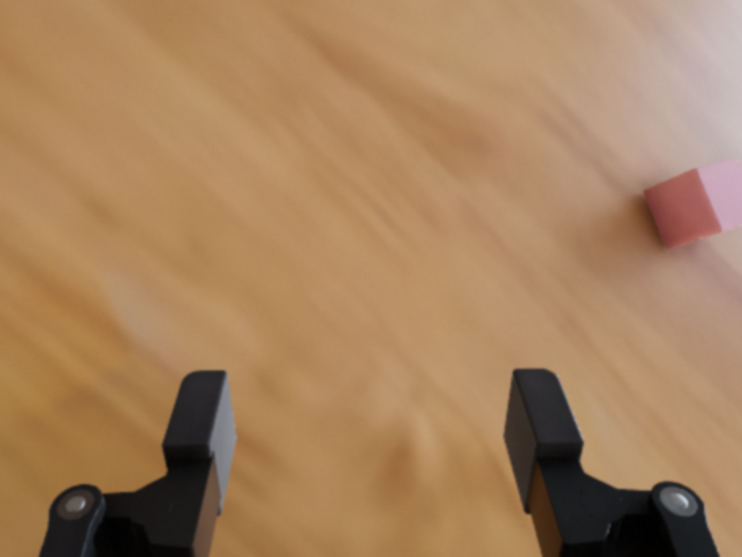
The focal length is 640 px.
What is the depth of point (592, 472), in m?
0.255
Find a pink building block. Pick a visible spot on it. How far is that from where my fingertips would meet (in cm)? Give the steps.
Where the fingertips would meet: pixel (370, 420), depth: about 12.1 cm
Pink building block: pixel (711, 185), depth: about 28.2 cm
Forward = object depth - fingertip depth = 28.2 - 12.1 = 16.1 cm
Right of the fingertips: about 15.4 cm
Down from the fingertips: about -5.8 cm
Distance = sqrt(forward^2 + right^2 + down^2) = sqrt(16.1^2 + 15.4^2 + (-5.8)^2) = 23.0 cm
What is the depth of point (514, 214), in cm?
27.6
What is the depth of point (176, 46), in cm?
23.8
